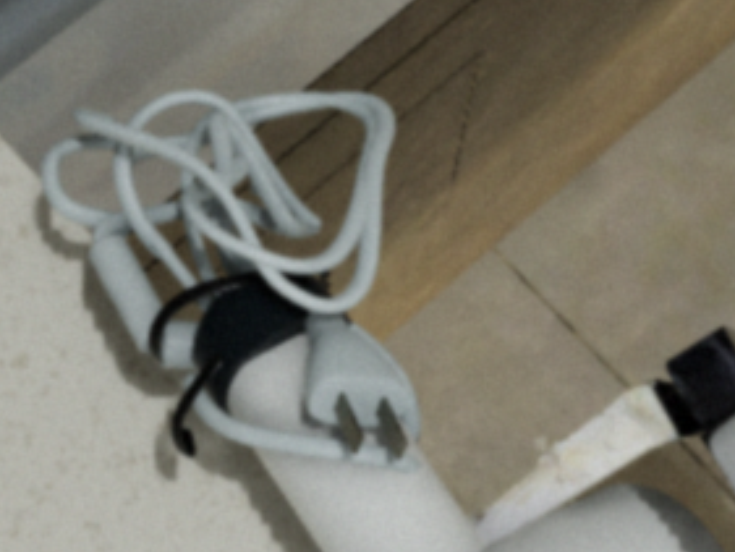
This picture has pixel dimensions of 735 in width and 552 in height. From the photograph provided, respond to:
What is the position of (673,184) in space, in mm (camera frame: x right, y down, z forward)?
(242, -72, 1667)

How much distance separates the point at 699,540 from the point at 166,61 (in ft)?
1.691

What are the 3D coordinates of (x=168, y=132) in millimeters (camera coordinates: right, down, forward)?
(-95, -69, 1005)

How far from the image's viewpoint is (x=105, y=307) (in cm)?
69.6

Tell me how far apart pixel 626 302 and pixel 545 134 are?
217mm

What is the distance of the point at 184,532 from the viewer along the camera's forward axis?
2.207 feet

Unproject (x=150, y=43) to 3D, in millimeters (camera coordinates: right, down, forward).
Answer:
(-105, -113, 1020)

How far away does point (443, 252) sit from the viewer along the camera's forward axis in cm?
152.2

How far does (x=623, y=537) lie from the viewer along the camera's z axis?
567 mm

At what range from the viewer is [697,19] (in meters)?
1.541

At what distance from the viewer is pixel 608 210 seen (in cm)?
165.8

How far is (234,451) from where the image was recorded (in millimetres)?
682

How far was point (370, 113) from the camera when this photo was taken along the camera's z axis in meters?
0.640

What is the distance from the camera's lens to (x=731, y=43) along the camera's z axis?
1704mm

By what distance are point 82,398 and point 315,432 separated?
0.438ft
